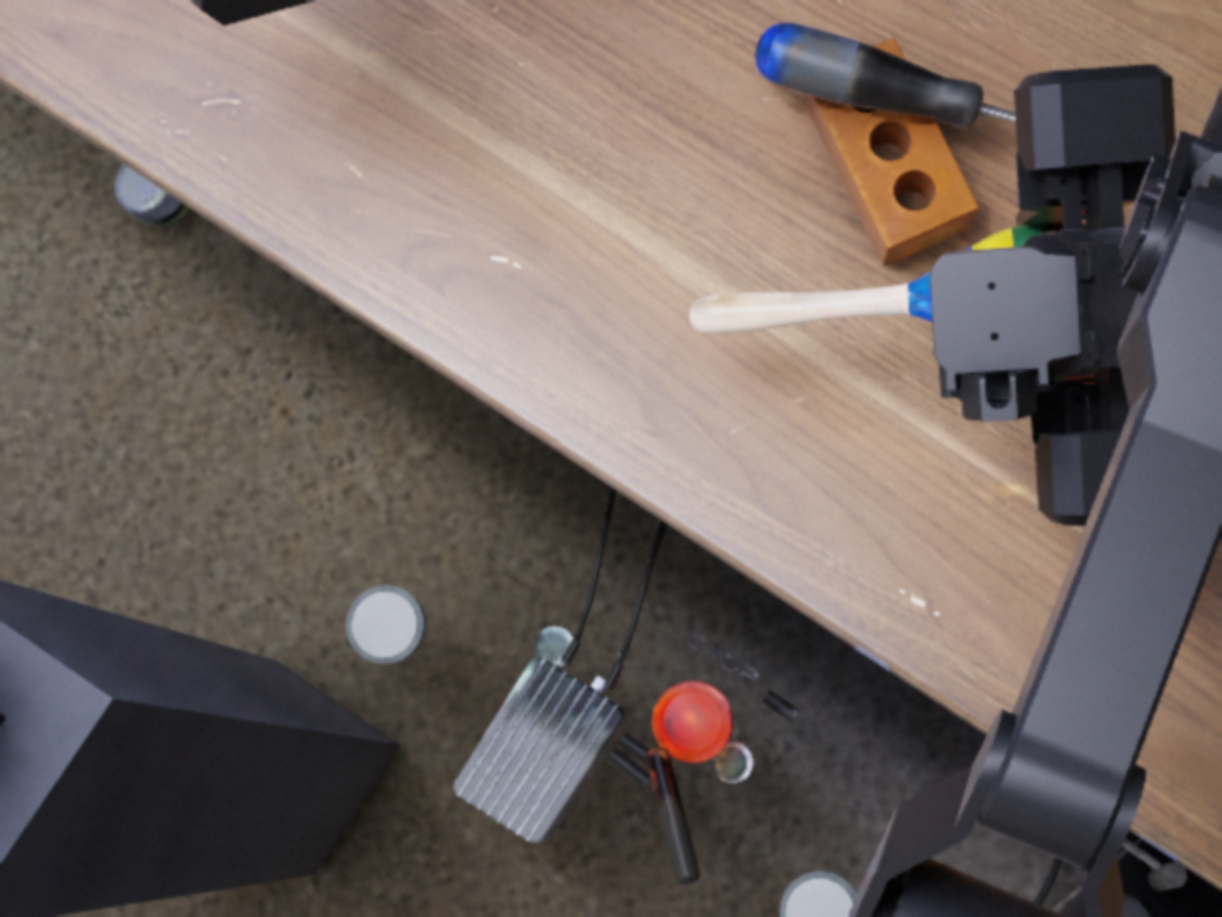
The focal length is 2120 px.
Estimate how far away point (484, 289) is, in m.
1.10
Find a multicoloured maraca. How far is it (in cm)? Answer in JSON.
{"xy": [741, 312], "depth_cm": 96.9}
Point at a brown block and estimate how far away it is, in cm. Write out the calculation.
Location: (883, 180)
Edge pixels: (842, 183), (943, 134)
Span in the image = sqrt((943 - 842)**2 + (183 - 134)**2) = 112 px
Real span ~ 5.9 cm
Depth = focal length * real span / span in the image = 2120 * 5.9 / 112 = 111.7 cm
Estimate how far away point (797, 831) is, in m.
1.90
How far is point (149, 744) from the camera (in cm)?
119.1
